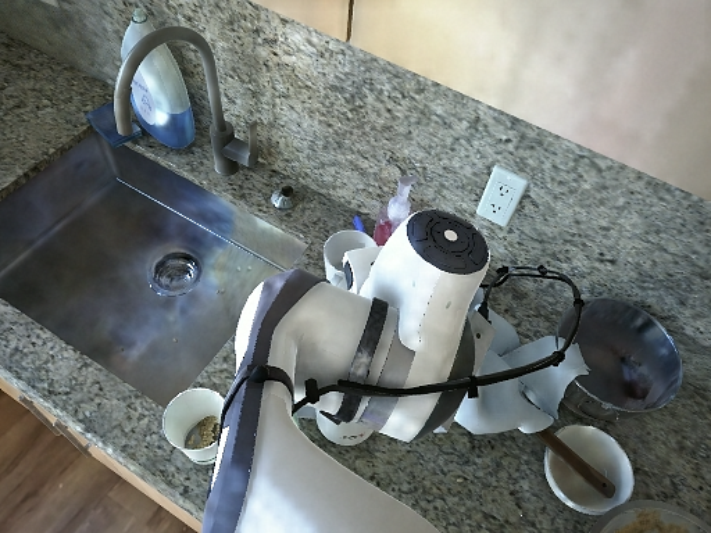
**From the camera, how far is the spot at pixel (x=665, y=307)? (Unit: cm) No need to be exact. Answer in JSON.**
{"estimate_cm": 89}

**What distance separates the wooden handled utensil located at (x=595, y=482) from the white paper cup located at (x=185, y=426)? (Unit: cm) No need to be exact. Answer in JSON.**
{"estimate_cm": 60}

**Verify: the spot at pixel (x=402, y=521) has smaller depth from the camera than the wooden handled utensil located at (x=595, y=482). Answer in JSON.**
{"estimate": true}

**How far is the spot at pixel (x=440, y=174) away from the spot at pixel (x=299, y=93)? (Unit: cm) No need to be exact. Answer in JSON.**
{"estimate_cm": 28}

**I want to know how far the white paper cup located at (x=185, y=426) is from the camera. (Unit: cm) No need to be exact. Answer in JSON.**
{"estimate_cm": 84}

